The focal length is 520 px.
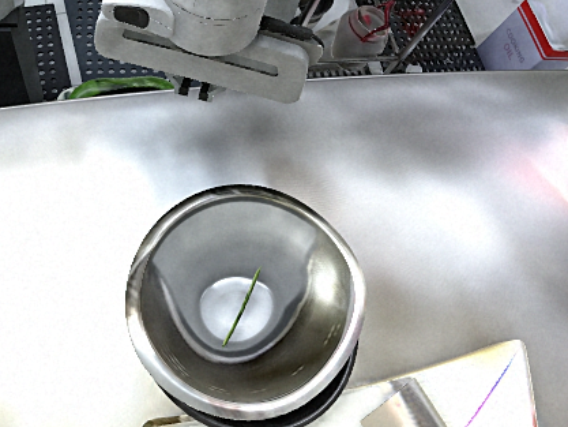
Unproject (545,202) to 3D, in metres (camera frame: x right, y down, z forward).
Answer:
(0.415, -0.010, 0.757)

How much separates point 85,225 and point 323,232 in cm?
25.9

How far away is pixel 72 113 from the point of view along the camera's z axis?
0.577 metres

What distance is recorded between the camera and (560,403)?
0.664m

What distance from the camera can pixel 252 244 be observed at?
20.65 inches

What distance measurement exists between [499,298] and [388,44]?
4.584 ft

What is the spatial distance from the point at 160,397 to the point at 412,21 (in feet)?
5.978

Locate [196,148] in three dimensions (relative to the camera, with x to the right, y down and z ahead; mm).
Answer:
(-104, -78, 612)

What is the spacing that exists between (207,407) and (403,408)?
230 mm

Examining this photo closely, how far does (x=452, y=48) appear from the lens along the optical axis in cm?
196.2

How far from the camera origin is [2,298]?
0.493 meters

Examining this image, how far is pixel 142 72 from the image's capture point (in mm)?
1549

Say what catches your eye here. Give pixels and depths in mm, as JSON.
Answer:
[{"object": "steel bowl", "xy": [176, 321], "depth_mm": 470}]

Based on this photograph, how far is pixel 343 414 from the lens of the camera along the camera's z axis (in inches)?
20.36

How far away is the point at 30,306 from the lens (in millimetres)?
500
